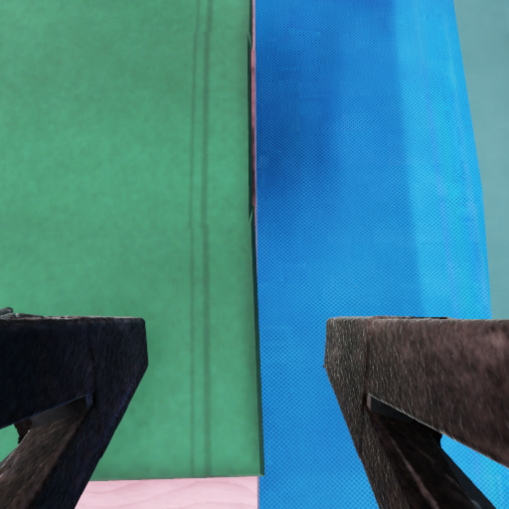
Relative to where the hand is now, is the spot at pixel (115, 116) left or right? left
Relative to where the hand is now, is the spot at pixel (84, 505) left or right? left
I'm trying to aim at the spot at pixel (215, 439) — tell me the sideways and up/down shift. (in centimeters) left by 0 and down by 4
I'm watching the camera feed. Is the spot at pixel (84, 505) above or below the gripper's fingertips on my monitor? below
